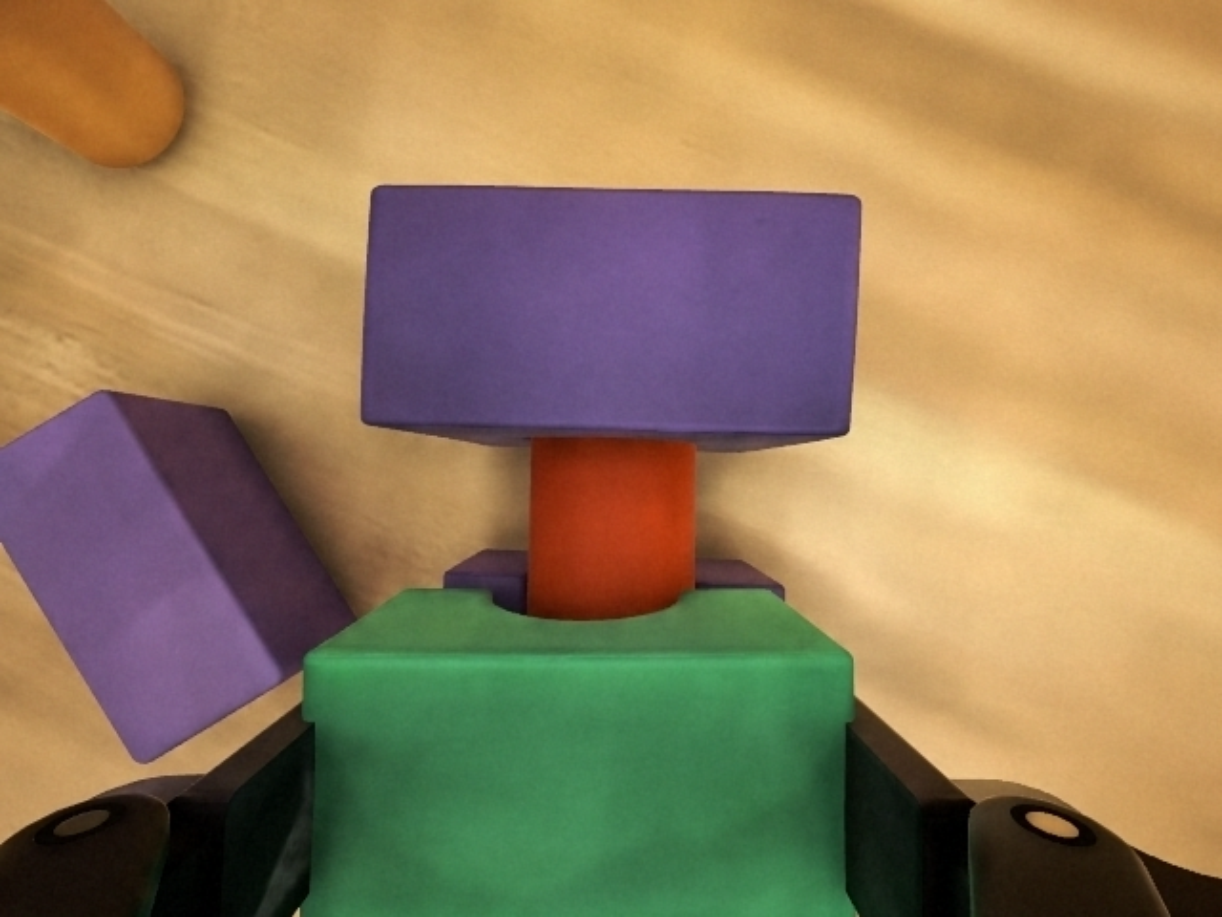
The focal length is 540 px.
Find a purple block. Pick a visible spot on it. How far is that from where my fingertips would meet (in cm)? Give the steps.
Where the fingertips would meet: pixel (588, 714), depth ~ 10.0 cm
Purple block: pixel (180, 509), depth ~ 12.0 cm
Ahead = object depth - fingertip depth = 12.0 - 10.0 = 2.0 cm
Right of the fingertips ~ -9.1 cm
Down from the fingertips ~ -3.6 cm
Distance = sqrt(ahead**2 + right**2 + down**2) = sqrt(2.0**2 + (-9.1)**2 + (-3.6)**2) = 10.0 cm
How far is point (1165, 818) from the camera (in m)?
0.155
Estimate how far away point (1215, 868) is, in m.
0.155
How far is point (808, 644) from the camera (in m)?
0.077
